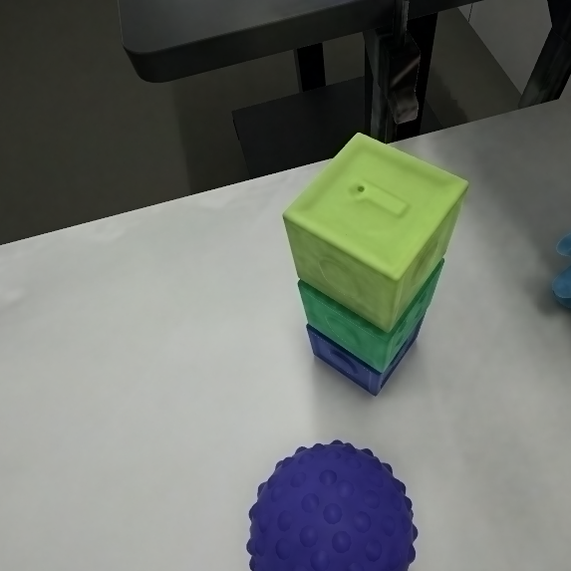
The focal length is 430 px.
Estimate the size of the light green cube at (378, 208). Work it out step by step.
Physical size ≈ 7.3 cm
Opposite edges: (326, 294), (411, 156)
Apparent size = √((411 - 326)² + (294 - 156)²) = 162 px
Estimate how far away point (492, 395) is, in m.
0.29
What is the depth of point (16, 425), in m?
0.30
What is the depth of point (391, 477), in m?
0.22
